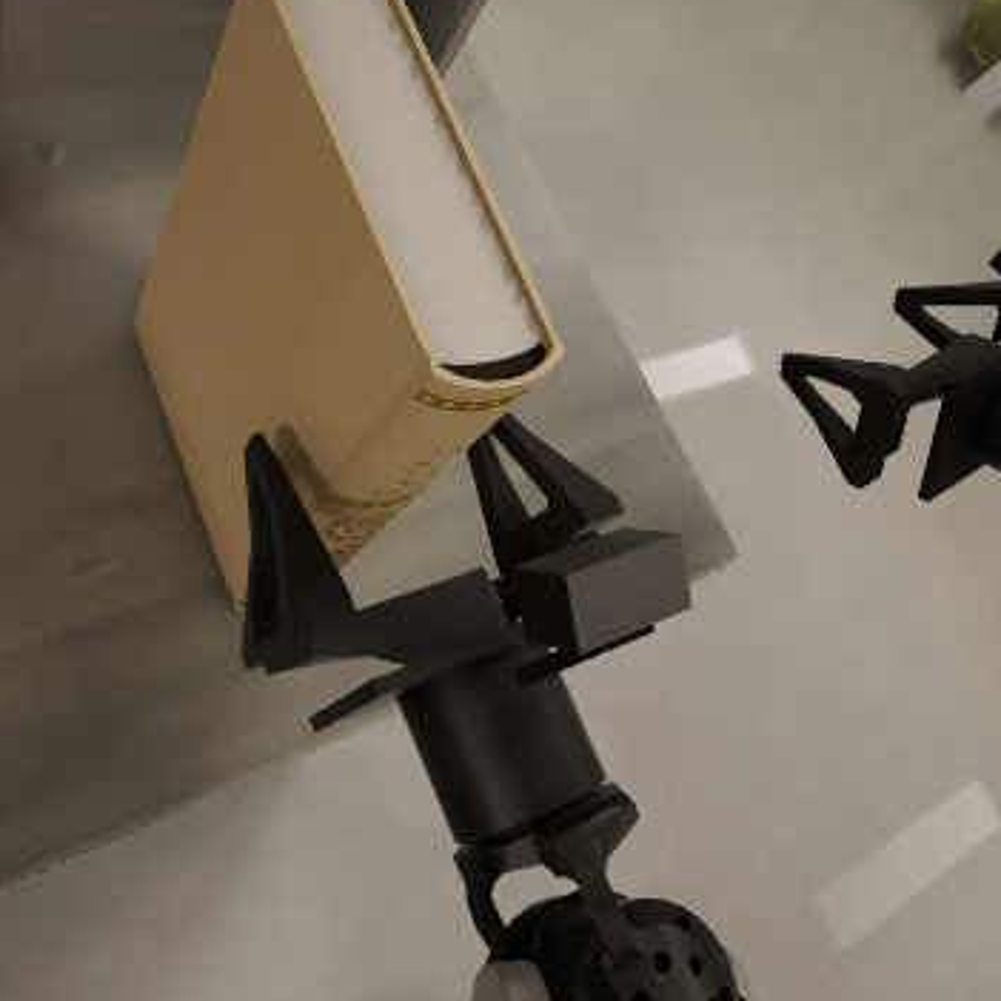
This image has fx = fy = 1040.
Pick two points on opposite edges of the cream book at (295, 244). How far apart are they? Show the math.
Actual size ≈ 16.6 cm
Edge pixels: (214, 61), (410, 502)
Apparent size = √((410 − 214)² + (502 − 61)²) = 483 px
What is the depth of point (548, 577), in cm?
27.8
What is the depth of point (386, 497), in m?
0.360
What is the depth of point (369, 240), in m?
0.298
